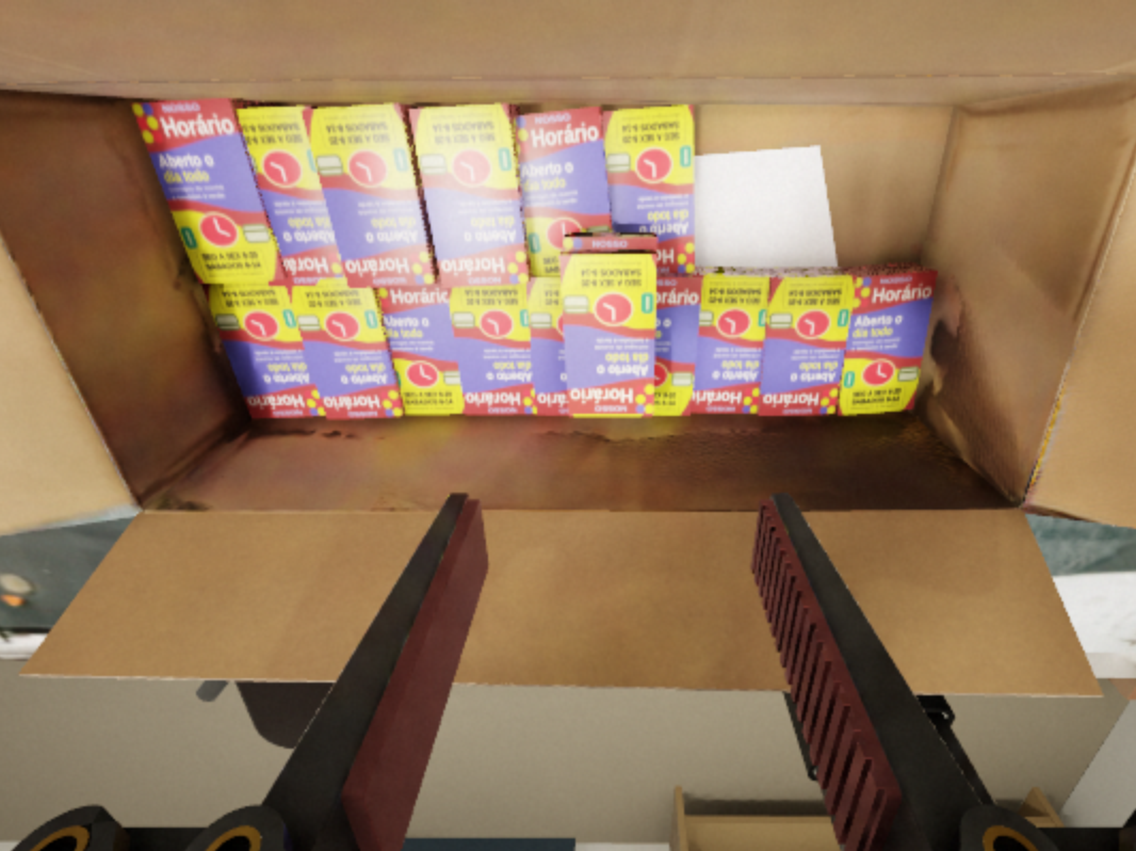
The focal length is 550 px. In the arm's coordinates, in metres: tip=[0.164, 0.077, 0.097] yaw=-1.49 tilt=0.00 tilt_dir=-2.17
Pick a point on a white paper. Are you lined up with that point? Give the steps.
White paper: at (753, 222)
Where the gripper would land: (617, 326)
Offset right in the picture ≈ 0.085 m
Offset up in the picture ≈ 0.044 m
Picture right, in the arm's axes = (cos(yaw), sin(yaw)) = (cos(-1.49), sin(-1.49)) = (0.081, -0.997)
Picture up, in the arm's axes = (-sin(yaw), cos(yaw)) = (0.997, 0.081)
Move = offset right × picture right + offset up × picture up = 0.085 × (0.081, -0.997) + 0.044 × (0.997, 0.081) = (0.051, -0.081) m
New position = tip + move = (0.164, 0.077) + (0.051, -0.081) = (0.215, -0.004) m
Length of the move = √(0.051² + (-0.081)²) = 0.096 m
Lined up (within 0.02 m)? 0.096 ≥ 0.02, so no
